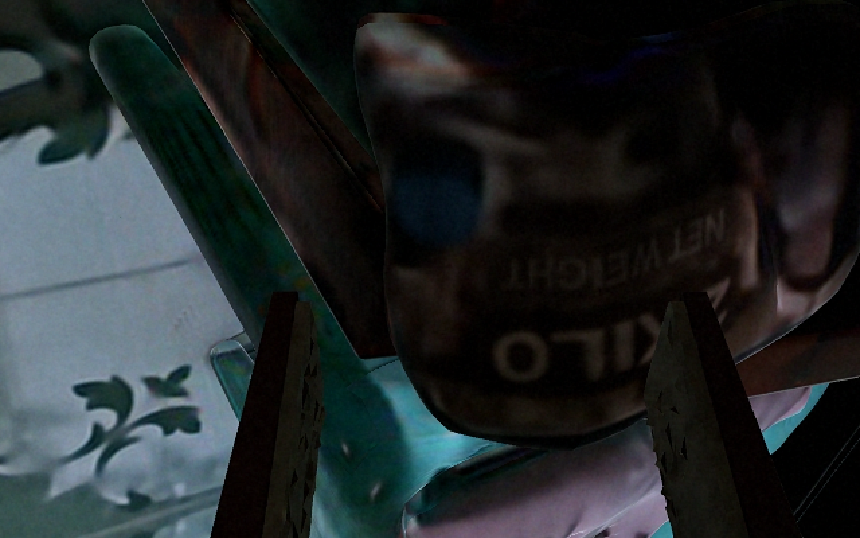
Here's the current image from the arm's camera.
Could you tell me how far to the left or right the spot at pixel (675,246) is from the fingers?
3.7 cm right
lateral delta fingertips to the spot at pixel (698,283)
4.3 cm right
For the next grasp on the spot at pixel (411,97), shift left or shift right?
left
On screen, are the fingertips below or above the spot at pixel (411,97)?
below
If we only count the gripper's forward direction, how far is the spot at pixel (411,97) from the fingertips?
3.8 cm
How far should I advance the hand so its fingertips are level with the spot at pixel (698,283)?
3.1 cm
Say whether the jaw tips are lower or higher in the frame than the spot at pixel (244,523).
higher
